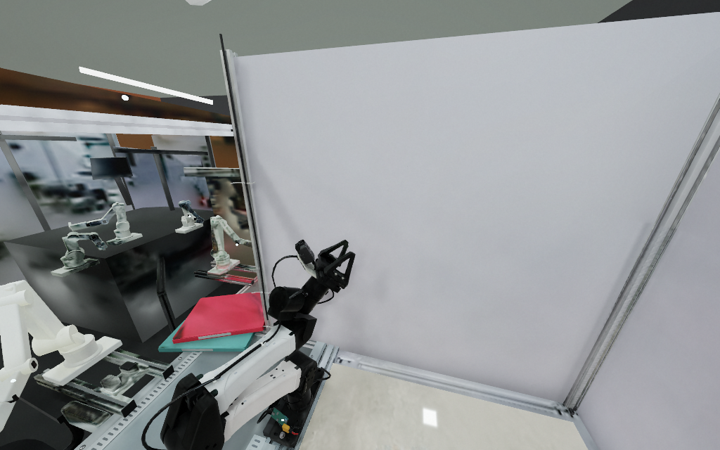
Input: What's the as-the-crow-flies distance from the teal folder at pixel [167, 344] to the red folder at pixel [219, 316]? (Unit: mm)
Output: 170
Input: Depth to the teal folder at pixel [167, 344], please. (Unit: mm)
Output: 813
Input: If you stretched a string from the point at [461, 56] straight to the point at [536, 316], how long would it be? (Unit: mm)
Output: 670
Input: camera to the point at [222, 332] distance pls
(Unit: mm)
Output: 843
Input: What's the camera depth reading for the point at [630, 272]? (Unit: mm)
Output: 518
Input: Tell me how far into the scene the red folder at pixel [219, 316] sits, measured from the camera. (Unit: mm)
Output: 918
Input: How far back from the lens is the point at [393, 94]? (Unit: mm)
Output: 523
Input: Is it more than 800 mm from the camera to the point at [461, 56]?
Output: No.
